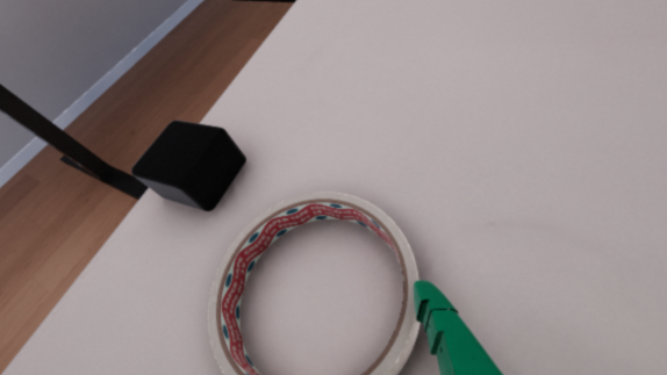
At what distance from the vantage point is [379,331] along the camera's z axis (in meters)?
0.144

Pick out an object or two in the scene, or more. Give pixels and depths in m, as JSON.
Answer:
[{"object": "black block", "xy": [201, 158], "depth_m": 0.186}, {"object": "masking tape roll", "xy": [221, 336], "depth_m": 0.141}]

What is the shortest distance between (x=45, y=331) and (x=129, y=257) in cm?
5.4

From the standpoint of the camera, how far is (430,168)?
179mm

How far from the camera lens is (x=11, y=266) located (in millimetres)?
1299

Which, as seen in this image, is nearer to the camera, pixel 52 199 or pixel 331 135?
pixel 331 135

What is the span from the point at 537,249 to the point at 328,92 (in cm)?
15.8

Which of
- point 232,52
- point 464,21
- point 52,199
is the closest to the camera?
point 464,21

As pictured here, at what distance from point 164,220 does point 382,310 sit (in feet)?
0.471

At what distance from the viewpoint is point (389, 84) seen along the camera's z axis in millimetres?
223

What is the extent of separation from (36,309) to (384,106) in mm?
1464

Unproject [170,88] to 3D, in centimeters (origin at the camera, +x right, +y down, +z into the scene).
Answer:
(-81.3, -49.4, 169.1)

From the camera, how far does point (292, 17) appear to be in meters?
0.302

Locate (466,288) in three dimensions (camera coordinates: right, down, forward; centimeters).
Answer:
(5.6, 4.2, 14.3)

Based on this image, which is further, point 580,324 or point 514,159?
point 514,159

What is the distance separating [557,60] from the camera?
0.644 feet

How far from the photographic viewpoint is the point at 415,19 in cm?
25.4

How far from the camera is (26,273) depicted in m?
1.259
